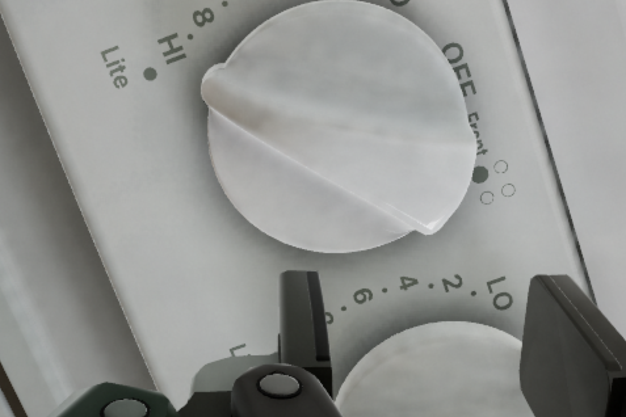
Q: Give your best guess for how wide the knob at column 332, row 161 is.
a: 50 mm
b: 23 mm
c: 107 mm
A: a
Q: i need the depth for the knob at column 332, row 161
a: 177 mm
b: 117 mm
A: a
